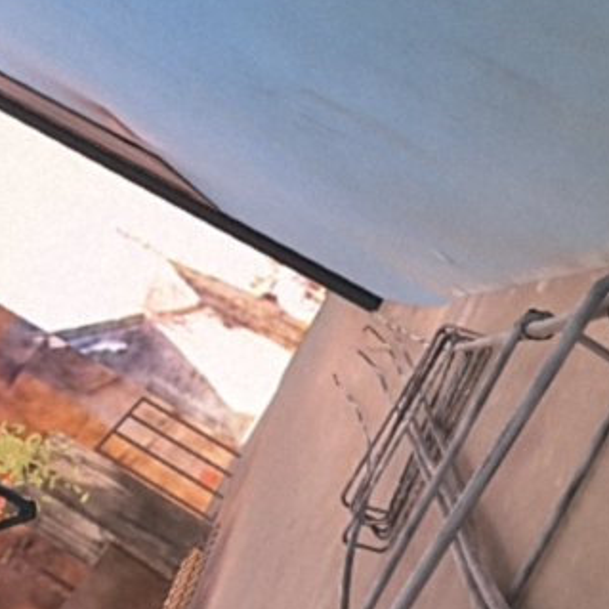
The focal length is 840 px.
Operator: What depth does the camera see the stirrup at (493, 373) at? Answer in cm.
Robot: Close to 48.2 centimeters.
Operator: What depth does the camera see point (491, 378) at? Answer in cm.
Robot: Close to 48.2 centimeters.
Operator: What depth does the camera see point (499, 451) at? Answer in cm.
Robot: Close to 30.7 centimeters.
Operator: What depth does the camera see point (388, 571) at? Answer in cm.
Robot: Close to 48.1 centimeters.
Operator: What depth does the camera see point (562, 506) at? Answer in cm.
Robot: Close to 47.0 centimeters.
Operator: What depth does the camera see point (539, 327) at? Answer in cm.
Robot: Close to 44.3 centimeters.
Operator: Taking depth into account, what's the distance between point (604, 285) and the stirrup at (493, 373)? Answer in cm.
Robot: About 18.4 centimeters, straight-line.
